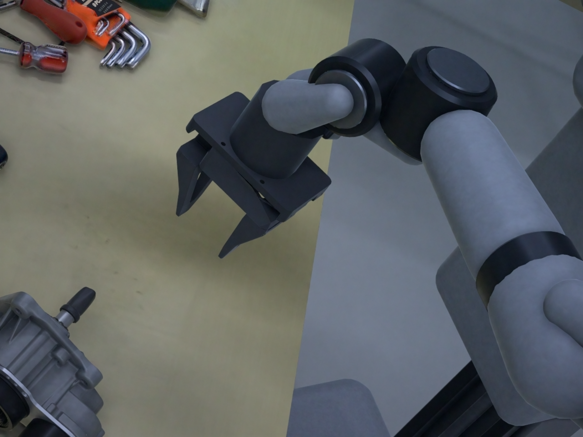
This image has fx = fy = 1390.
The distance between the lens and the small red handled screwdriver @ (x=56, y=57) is 4 feet.
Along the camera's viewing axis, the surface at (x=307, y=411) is 6 feet out.
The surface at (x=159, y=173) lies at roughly 4 feet from the camera.
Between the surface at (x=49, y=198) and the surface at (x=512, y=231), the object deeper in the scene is the surface at (x=49, y=198).
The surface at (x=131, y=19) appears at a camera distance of 5 feet.
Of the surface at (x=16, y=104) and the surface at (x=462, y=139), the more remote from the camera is the surface at (x=16, y=104).
